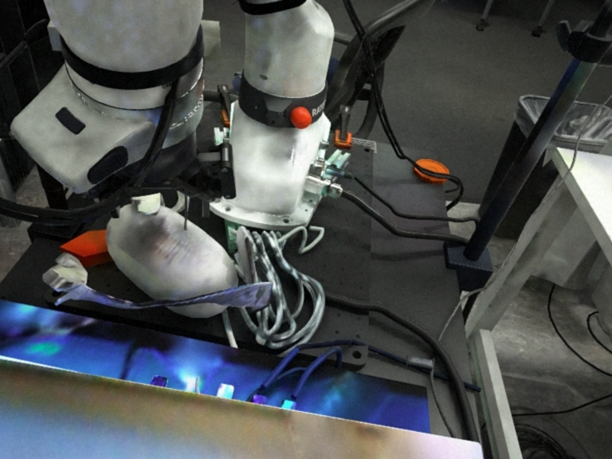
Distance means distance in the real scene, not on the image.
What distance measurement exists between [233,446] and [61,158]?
0.223 m

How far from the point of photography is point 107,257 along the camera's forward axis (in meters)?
0.576

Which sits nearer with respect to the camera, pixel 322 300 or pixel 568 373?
pixel 322 300

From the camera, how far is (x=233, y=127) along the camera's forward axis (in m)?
0.636

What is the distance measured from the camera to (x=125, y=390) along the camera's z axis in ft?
1.109

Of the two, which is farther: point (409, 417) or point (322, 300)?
point (322, 300)

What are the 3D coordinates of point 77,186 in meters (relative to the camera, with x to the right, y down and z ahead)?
(-0.146, -0.028, 0.295)

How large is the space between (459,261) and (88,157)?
21.12 inches

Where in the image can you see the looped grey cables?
(261, 333)

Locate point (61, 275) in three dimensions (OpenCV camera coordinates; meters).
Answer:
(-0.224, 0.042, 0.422)

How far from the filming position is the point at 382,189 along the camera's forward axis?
80.2cm

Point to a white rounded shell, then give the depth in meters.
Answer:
(186,289), 0.485 meters

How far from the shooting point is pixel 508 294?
122.0cm

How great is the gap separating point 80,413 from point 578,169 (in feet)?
3.188

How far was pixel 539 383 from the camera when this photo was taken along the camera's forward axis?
1.458 meters

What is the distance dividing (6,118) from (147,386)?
5.247ft

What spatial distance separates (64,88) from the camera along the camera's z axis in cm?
30.2

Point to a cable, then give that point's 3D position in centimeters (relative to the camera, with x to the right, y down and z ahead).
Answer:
(345, 194), at (5.3, -4.9, 64.5)

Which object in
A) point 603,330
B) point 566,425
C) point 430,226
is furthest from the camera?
point 603,330

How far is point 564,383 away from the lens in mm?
1472
